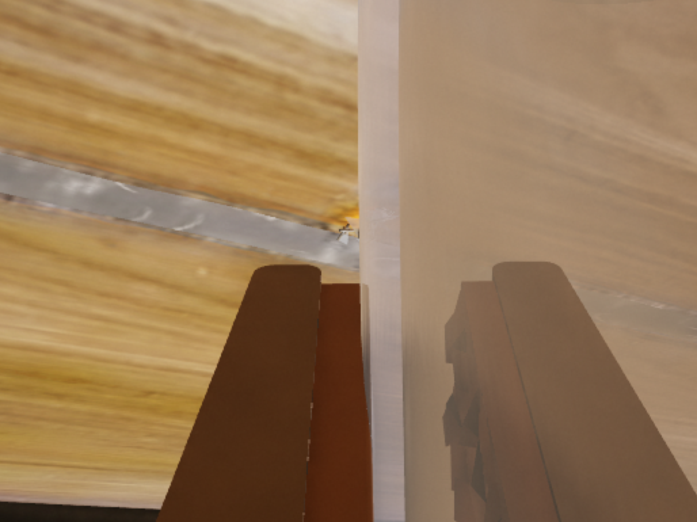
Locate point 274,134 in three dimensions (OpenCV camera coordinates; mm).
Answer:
(-18, -30, 234)

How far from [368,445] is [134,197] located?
21.2 cm

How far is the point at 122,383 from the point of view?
0.35m

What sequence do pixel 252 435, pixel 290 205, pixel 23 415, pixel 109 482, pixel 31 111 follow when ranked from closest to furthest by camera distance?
pixel 252 435, pixel 31 111, pixel 290 205, pixel 23 415, pixel 109 482

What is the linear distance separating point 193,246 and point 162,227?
14 mm

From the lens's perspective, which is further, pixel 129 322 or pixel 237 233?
pixel 129 322

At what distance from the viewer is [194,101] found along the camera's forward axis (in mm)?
219

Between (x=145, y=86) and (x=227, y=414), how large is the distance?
0.17 meters

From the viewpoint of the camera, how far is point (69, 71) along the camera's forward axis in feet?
0.67

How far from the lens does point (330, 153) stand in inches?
9.62

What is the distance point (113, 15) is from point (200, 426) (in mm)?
160

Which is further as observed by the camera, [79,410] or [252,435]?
[79,410]

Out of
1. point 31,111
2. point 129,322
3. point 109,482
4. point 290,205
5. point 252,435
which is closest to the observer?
point 252,435

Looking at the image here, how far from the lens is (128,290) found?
29.4 cm

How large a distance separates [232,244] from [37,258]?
0.05m

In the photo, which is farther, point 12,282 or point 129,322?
point 129,322

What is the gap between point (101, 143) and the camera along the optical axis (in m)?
0.23

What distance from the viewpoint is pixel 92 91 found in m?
0.21

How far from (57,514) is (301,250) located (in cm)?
26.2

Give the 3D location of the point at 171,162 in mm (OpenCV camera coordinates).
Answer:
(-43, -24, 238)

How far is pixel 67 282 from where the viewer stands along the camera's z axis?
0.932 feet

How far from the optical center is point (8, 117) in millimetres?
215

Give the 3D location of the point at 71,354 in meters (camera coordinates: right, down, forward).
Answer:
(-0.093, 0.031, 0.328)
